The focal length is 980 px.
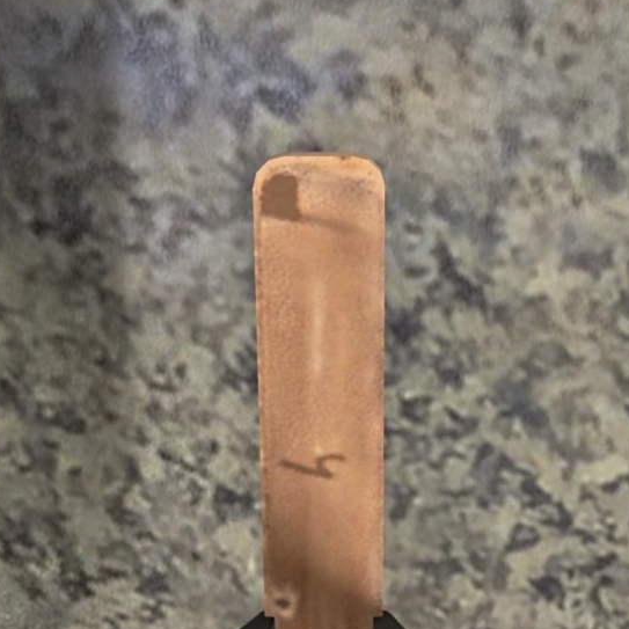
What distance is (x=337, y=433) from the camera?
0.538ft

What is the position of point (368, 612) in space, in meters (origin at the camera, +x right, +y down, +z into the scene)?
(0.010, 0.052, 0.173)

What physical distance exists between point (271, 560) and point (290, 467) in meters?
0.018

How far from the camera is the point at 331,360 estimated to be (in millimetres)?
161

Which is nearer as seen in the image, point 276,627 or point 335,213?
point 335,213

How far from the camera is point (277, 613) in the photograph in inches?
6.84

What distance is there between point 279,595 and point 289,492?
20 millimetres

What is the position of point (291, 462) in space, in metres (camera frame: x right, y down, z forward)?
(-0.004, 0.025, 0.166)

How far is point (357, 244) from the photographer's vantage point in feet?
0.509

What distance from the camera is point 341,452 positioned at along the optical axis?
165mm

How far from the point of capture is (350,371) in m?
0.161

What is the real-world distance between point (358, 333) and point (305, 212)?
21mm

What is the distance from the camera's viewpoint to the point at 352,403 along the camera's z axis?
0.163m

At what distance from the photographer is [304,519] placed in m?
0.169
